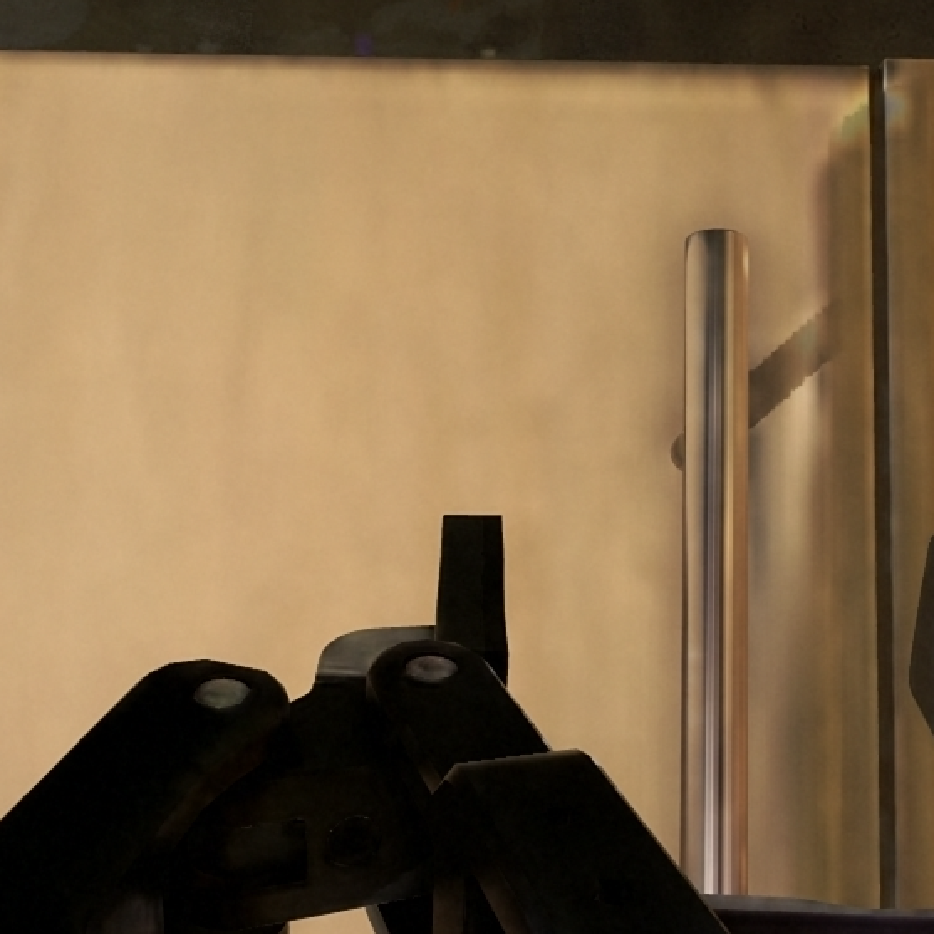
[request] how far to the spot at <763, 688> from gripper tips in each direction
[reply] Right: 3.0 cm, down: 6.6 cm, forward: 9.2 cm.
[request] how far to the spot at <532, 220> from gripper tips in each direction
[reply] Left: 1.9 cm, up: 2.1 cm, forward: 14.0 cm.
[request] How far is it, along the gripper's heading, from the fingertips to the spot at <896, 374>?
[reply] 12.4 cm.
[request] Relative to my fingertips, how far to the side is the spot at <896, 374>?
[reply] Right: 5.8 cm.
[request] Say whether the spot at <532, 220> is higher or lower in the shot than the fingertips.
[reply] Higher.
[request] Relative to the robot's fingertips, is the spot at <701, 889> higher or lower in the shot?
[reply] Lower.
